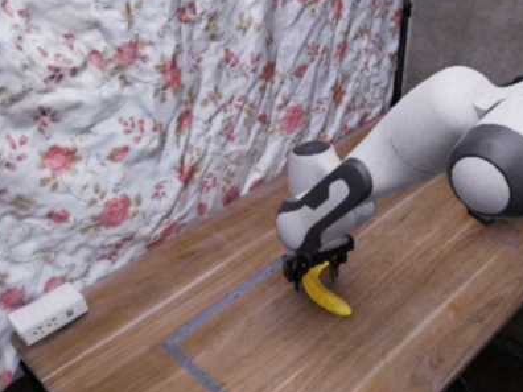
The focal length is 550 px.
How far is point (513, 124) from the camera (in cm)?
55.2
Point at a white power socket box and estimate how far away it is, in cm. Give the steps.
Location: (61, 298)
Edge pixels: (39, 297), (59, 329)
Size in the image = √((59 - 39)² + (329 - 297)²) = 38 px
Real size ≈ 8.2 cm
Distance from the camera = focal length · real size / size in the image = 550 · 8.2 / 38 = 118.7 cm
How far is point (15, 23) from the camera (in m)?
0.885
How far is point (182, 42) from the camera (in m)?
1.127
